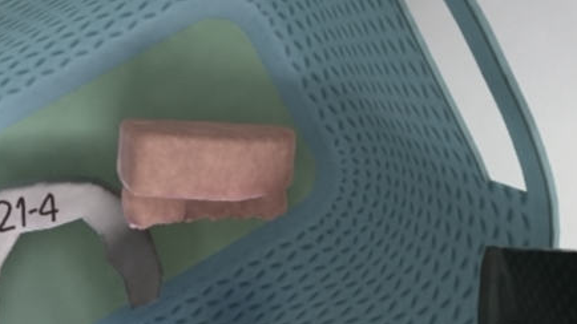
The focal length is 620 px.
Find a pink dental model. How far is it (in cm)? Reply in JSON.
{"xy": [251, 157], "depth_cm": 15.7}
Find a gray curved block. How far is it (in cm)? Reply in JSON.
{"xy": [107, 213], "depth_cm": 17.1}
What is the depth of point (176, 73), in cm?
18.7
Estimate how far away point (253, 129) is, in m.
0.173
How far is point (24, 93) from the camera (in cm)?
18.0
